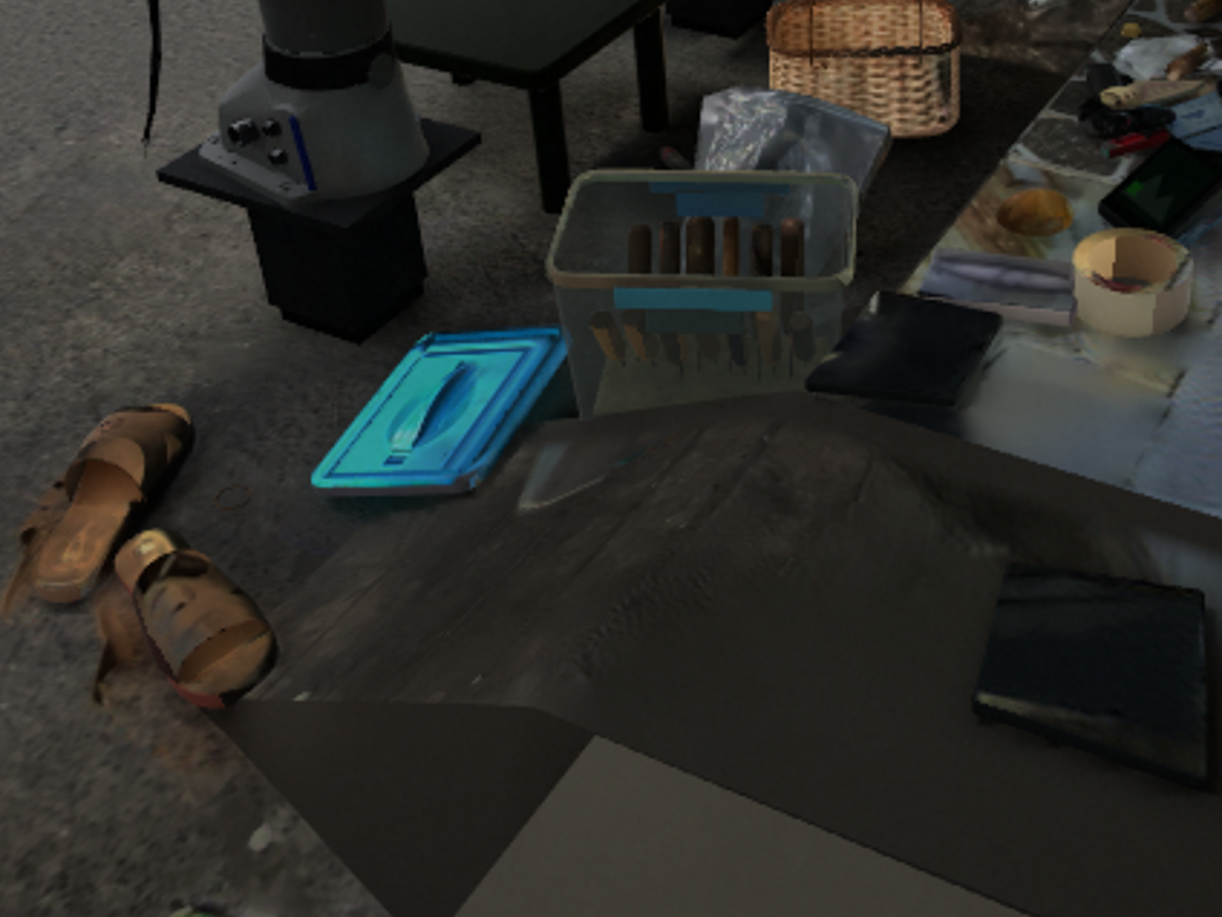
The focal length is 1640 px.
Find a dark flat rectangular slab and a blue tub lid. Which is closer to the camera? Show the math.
Dark flat rectangular slab: pixel (1145, 641), depth ≈ 105.9 cm
Blue tub lid: pixel (482, 376), depth ≈ 154.1 cm
Depths: 105.9 < 154.1
Closer to the camera: dark flat rectangular slab
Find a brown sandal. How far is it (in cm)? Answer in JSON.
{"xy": [183, 607], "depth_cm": 126.3}
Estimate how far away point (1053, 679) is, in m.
1.03
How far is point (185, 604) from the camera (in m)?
1.26
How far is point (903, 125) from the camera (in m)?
1.97
